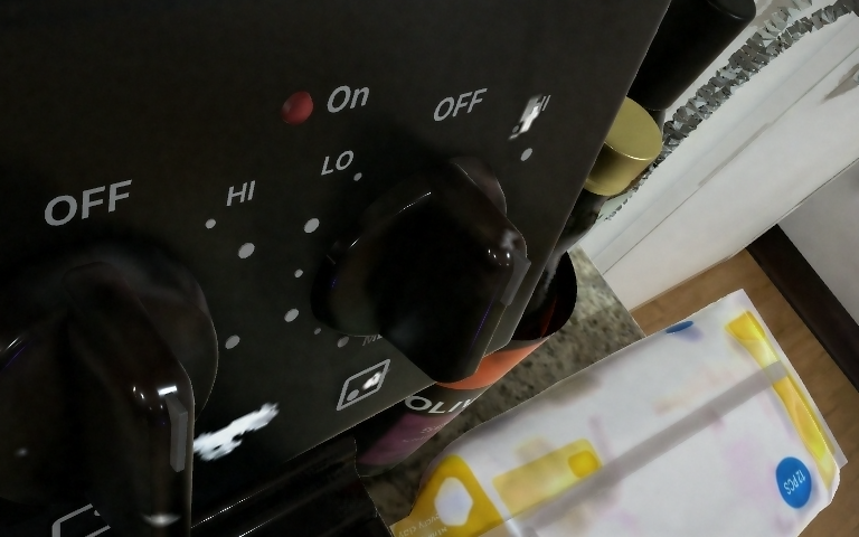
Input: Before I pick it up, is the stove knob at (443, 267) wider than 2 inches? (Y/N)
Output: N
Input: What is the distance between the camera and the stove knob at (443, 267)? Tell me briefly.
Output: About 6.9 inches.
